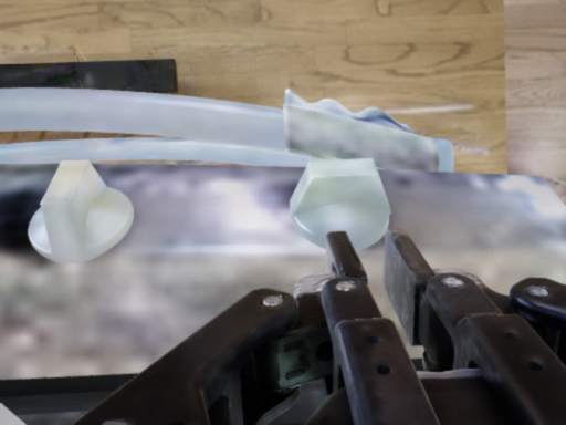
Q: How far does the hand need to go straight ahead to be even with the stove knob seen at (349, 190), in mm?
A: 64 mm
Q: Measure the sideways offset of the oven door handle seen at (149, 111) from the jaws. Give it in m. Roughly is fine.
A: left 0.11 m
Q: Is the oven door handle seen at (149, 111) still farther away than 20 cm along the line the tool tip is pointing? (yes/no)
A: no
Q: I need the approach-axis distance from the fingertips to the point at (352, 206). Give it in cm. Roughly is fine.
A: 7 cm
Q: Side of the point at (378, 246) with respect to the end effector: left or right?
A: right
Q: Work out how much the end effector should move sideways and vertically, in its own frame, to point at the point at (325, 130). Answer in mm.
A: right 2 mm and up 17 mm
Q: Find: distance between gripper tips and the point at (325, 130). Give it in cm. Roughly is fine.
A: 15 cm
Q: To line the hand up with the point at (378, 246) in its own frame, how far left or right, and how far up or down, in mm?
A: right 18 mm and down 22 mm
